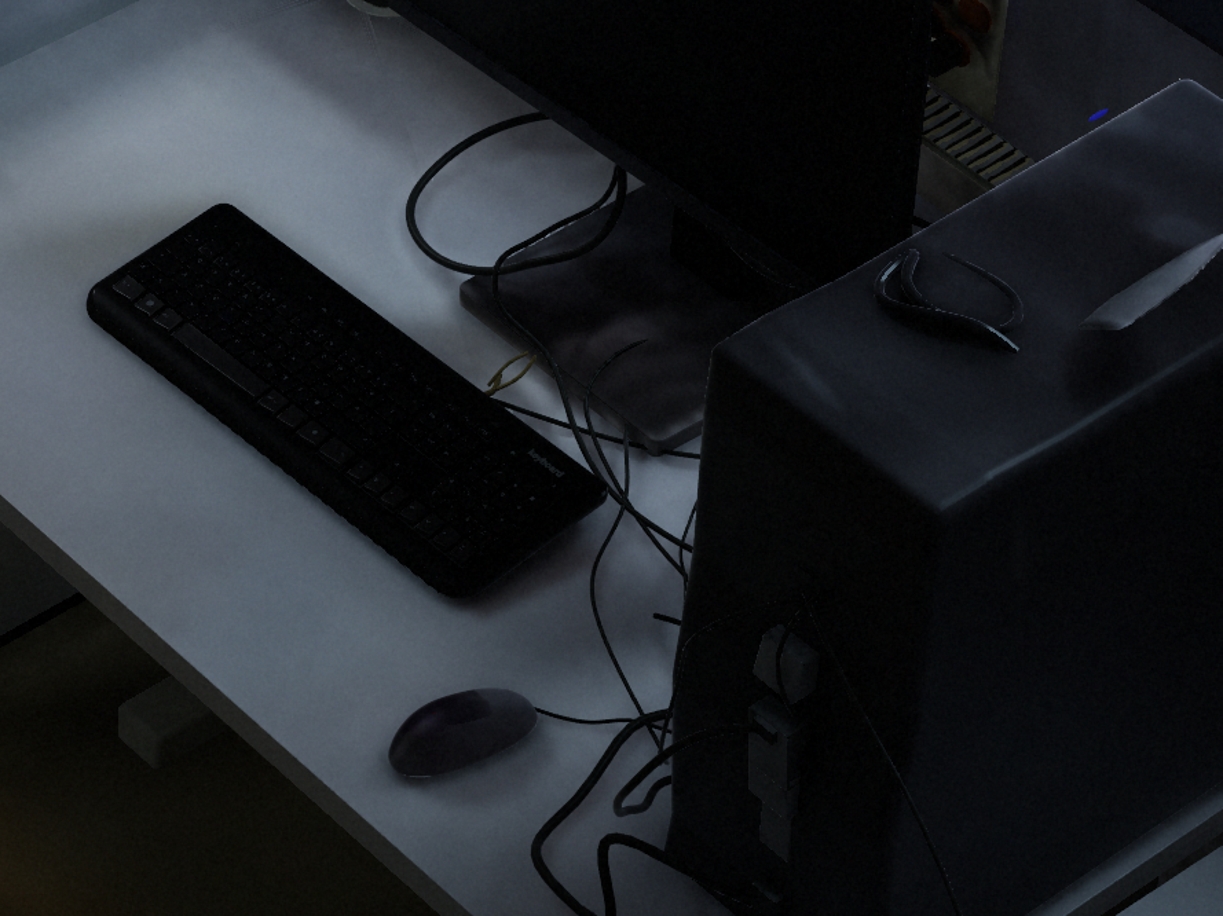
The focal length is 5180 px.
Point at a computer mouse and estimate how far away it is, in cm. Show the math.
Pixel: (473, 720)
Opposite edges: (388, 754), (533, 705)
Apparent span = sqrt((533 - 388)^2 + (754 - 705)^2) = 153 px
Physical span ≈ 11.5 cm
Distance from the camera = focal length * physical span / apparent span = 5180 * 11.5 / 153 = 389.3 cm
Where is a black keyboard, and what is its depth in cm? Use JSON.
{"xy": [229, 303], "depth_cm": 412.2}
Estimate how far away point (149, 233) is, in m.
4.216
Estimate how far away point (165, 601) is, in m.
3.899
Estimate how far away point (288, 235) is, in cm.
422.1
